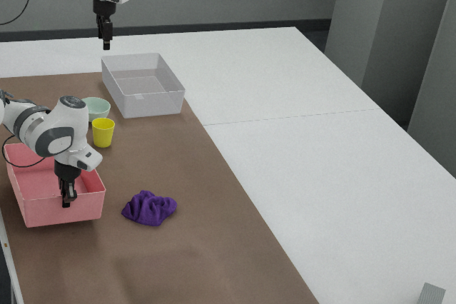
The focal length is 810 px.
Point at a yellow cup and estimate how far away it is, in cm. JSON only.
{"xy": [107, 125], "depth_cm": 277.0}
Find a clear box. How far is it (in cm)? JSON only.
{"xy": [135, 95], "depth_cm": 286.9}
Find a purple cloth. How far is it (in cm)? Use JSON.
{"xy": [150, 212], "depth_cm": 242.2}
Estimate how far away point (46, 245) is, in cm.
230.5
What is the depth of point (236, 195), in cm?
260.2
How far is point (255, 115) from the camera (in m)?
3.052
